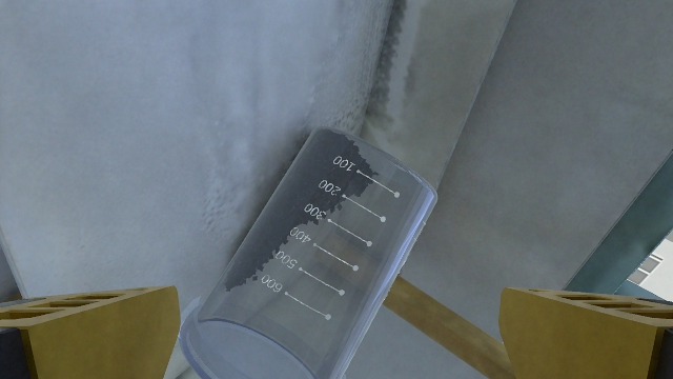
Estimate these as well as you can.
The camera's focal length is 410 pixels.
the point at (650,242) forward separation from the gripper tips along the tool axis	7 in
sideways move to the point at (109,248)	4 in left
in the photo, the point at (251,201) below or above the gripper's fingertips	above
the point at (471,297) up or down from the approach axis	down
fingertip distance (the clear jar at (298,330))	3 in
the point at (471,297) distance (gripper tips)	12 in
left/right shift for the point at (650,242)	9 in right
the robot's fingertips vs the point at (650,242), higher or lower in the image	lower
